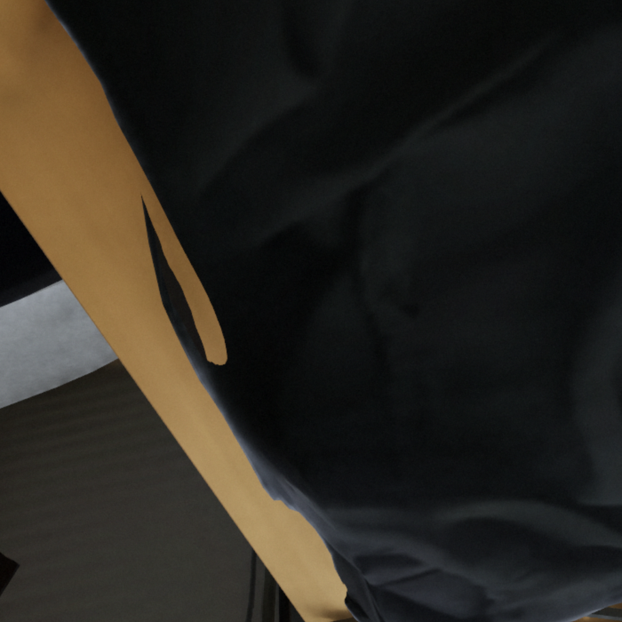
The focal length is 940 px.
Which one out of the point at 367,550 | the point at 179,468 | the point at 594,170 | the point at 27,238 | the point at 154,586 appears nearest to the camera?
the point at 594,170

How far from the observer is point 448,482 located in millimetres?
269

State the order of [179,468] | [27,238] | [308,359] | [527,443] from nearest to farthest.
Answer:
[308,359], [527,443], [27,238], [179,468]

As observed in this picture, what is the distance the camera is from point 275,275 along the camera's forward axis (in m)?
0.204

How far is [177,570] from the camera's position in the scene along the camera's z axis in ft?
3.160

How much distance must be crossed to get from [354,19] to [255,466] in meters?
0.131

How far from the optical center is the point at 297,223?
0.196 meters

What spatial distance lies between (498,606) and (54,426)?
929 mm

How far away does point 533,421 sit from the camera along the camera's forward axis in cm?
25.5

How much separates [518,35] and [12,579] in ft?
3.255

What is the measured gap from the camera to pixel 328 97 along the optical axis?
17.9cm

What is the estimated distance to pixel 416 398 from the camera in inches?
9.41

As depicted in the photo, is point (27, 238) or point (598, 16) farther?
point (27, 238)

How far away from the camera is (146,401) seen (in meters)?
1.150

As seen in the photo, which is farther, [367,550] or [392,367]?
[367,550]

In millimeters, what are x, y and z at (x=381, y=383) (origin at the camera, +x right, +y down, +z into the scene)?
(18, 18, 232)

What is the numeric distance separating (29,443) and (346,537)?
95.6cm

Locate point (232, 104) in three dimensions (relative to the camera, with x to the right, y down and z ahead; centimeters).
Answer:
(-1.5, -3.9, 17.7)

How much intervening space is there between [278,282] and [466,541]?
0.434 feet

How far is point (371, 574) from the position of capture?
1.001 feet

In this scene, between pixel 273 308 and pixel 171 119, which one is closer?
pixel 171 119

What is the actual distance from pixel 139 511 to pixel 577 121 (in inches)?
36.06

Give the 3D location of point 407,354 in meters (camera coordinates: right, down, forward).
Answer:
(0.023, 0.011, 0.227)
